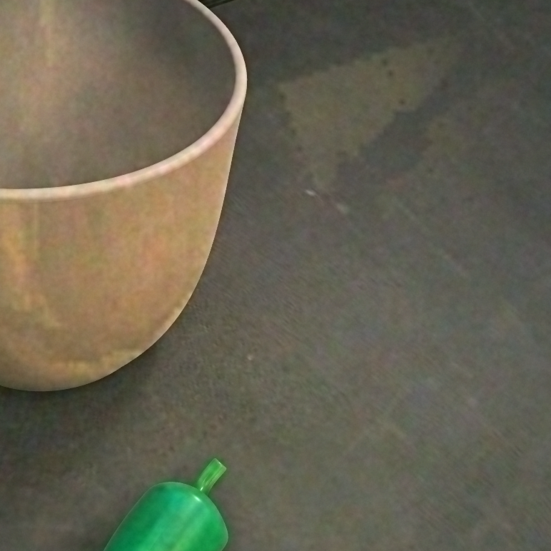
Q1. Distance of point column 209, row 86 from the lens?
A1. Depth: 11.1 inches.

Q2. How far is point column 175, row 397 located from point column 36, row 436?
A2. Around 1.9 inches.

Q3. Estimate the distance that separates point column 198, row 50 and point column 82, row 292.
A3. The distance is about 3.7 inches.

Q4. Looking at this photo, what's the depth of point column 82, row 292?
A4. Approximately 9.3 inches.

